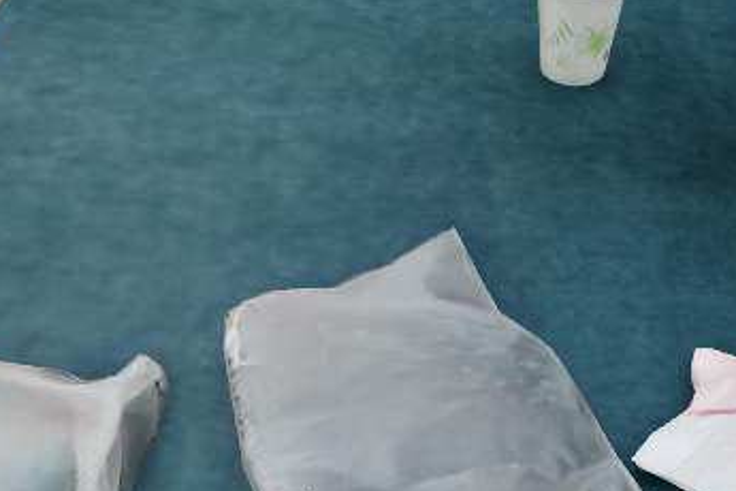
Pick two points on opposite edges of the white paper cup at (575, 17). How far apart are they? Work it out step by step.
Physical size ≈ 6.0 cm
Endpoints: (539, 17), (618, 17)
Apparent size = 618 − 539 = 79 px
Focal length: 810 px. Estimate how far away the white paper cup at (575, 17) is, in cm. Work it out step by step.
Distance = focal length × physical size ÷ apparent size = 810 × 6.0 ÷ 79 = 61.5 cm
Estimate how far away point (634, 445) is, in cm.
43.1
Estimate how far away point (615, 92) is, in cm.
64.7
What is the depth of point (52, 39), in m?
0.680
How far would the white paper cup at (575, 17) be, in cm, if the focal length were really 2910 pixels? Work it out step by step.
Distance = focal length × physical size ÷ apparent size = 2910 × 6.0 ÷ 79 = 221.0 cm
